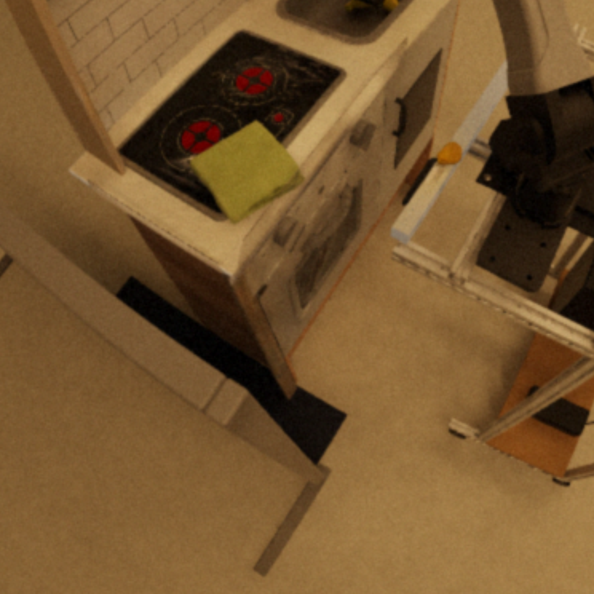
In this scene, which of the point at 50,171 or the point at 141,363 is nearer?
the point at 141,363

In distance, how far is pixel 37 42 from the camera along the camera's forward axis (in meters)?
0.47

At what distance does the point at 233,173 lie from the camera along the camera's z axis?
0.63 metres

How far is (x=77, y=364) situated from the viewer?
1.30 m

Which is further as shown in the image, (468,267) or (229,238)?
(229,238)

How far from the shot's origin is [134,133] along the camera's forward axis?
681 millimetres

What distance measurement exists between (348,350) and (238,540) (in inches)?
19.70

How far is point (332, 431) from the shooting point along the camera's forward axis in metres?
1.18

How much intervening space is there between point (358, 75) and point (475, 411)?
80.0 cm

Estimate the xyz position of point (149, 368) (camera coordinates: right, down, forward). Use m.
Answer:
(-0.097, 0.048, 0.350)

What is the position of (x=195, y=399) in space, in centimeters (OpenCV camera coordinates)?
(-6.4, 6.6, 33.9)

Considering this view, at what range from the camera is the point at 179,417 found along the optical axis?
48.42 inches

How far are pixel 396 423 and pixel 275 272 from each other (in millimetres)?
600

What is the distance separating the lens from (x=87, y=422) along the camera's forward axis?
124.0cm

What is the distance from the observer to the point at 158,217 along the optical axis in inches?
24.88

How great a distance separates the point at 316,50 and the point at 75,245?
0.98 metres

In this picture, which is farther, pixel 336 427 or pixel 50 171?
pixel 50 171
